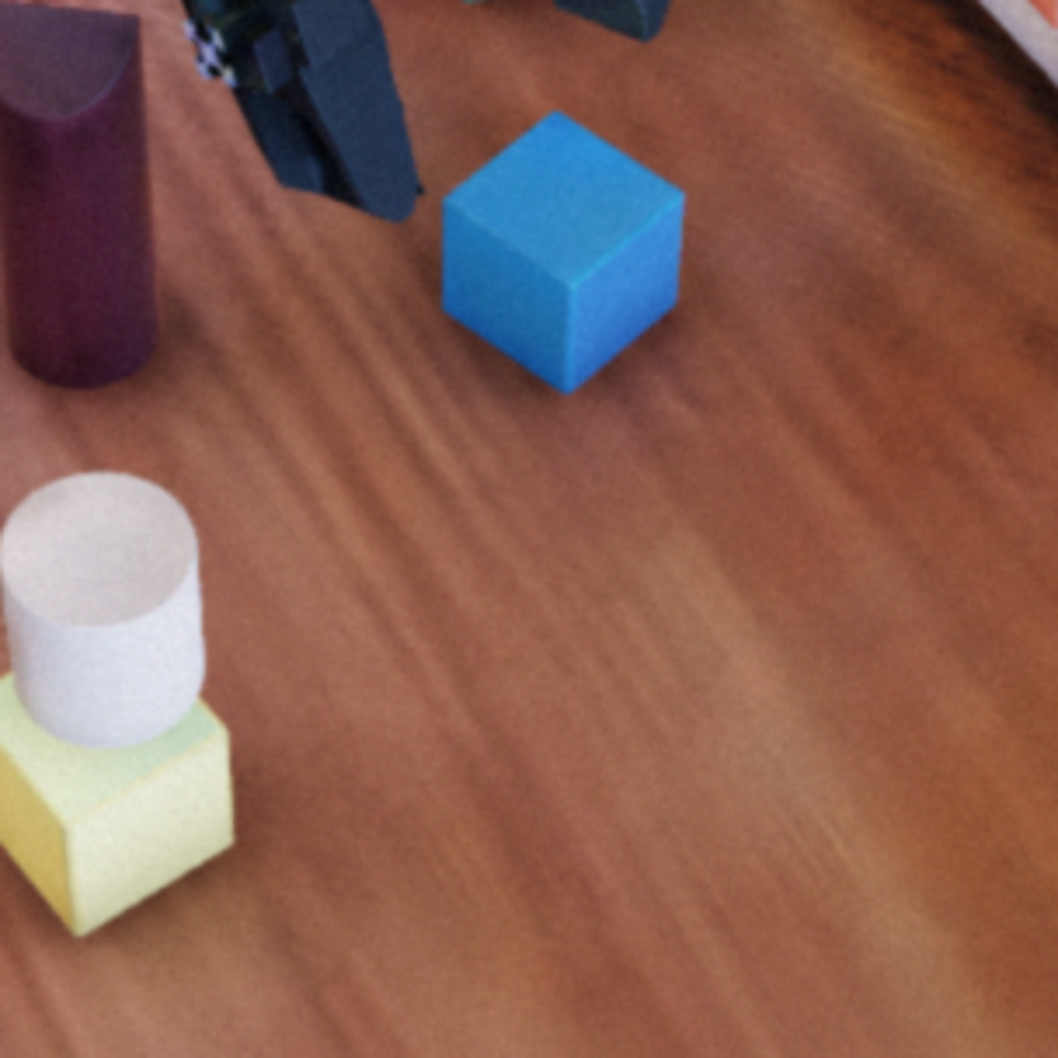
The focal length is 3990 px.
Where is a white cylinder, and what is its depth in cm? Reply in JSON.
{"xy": [64, 575], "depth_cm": 57.7}
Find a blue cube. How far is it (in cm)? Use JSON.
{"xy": [541, 220], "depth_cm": 66.3}
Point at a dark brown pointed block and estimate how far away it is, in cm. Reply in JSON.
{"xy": [95, 301], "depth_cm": 66.3}
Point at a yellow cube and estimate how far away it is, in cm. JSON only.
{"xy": [113, 812], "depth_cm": 58.9}
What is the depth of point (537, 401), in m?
0.68
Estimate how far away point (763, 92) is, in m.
0.72
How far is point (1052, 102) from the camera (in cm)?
71.7
